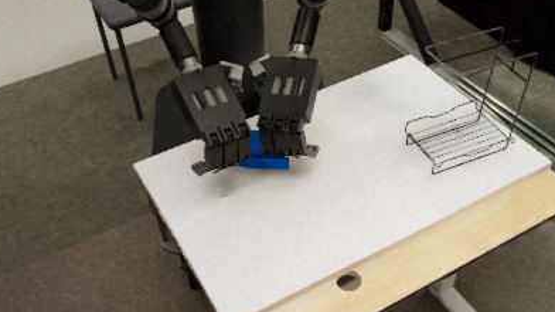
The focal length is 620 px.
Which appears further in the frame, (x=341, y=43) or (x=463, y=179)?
(x=341, y=43)

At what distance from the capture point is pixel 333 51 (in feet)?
9.196

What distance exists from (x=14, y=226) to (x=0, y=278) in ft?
0.720

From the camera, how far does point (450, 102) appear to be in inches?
60.73

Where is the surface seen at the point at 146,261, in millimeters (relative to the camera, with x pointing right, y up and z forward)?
(-422, -340, 2003)

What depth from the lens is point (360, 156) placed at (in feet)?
4.660

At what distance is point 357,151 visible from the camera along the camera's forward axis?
1435 millimetres

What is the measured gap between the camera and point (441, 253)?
1.239 metres

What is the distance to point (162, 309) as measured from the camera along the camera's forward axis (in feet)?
6.133

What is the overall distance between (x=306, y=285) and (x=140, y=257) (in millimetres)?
984

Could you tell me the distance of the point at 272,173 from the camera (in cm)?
139.5

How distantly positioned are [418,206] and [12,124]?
1.873 meters

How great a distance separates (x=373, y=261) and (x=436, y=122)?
433 millimetres

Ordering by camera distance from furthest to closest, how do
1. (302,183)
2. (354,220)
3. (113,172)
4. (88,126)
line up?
(88,126) > (113,172) > (302,183) > (354,220)

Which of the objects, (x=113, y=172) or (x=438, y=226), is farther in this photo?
(x=113, y=172)

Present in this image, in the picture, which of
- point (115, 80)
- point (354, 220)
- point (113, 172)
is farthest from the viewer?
point (115, 80)

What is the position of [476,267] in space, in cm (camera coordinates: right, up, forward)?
(61.5, -34.3, 192.5)

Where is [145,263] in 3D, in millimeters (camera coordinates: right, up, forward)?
(-426, -344, 2000)

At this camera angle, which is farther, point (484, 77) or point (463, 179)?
point (484, 77)

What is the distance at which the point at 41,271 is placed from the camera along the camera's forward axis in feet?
6.546

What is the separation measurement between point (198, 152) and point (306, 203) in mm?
300

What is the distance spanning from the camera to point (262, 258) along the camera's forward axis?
122.5cm

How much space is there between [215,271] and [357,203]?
333 millimetres
